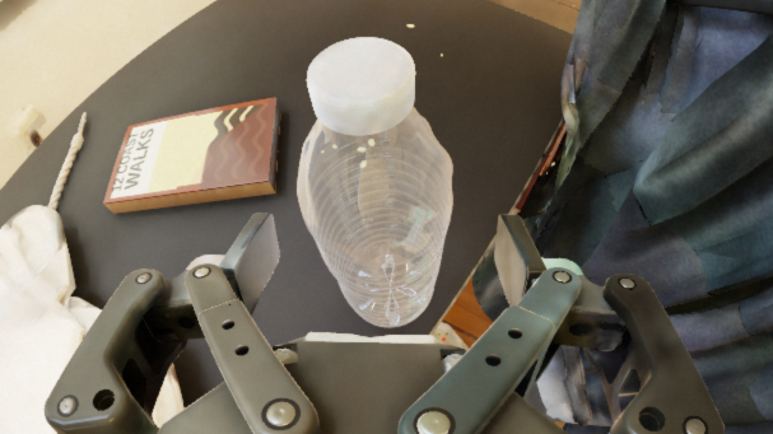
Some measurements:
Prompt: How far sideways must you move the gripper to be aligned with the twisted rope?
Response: 39.6 cm to the left

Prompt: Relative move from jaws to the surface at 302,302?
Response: 6.8 cm to the left, then 10.9 cm down, then 6.7 cm forward

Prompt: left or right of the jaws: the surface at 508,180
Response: Right

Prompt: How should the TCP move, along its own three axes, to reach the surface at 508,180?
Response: 9.6 cm to the right, then 4.9 cm down, then 15.6 cm forward

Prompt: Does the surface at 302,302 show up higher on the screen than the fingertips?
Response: No

